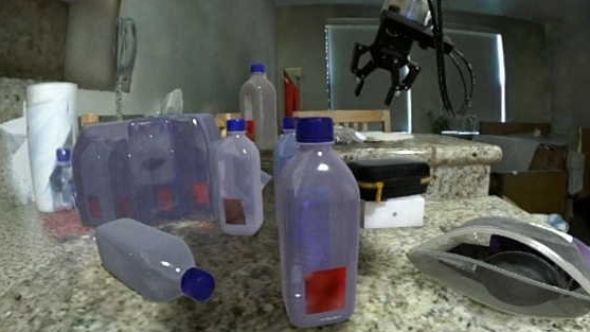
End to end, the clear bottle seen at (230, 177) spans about 0.180m.
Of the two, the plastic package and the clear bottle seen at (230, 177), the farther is the clear bottle.
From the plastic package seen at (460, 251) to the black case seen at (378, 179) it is 0.165m.
